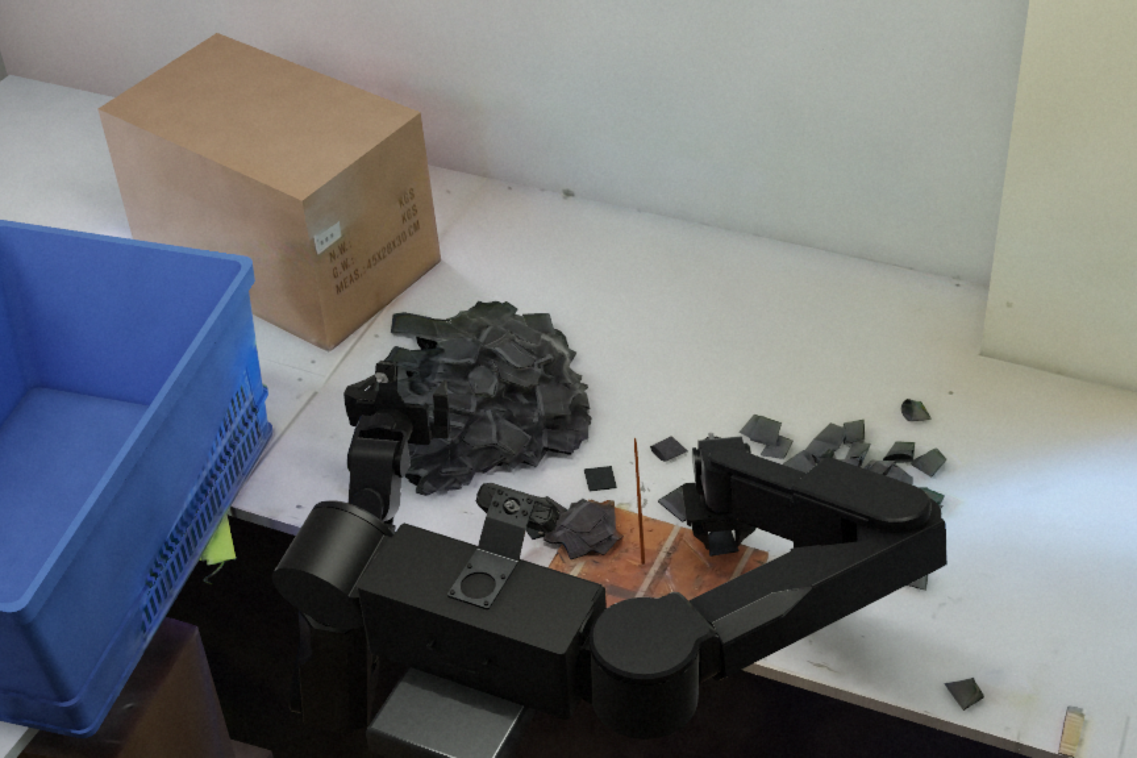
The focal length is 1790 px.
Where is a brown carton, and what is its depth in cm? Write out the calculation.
Location: (233, 170)
Edges: (110, 100), (438, 264)
Size in the image = √((438 - 110)² + (264 - 100)²) = 367 px
Real size ≈ 58.7 cm
Distance = focal length × real size / size in the image = 1790 × 58.7 / 367 = 286.3 cm
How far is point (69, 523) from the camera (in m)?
2.594
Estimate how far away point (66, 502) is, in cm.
262.6
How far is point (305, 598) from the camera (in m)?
2.115
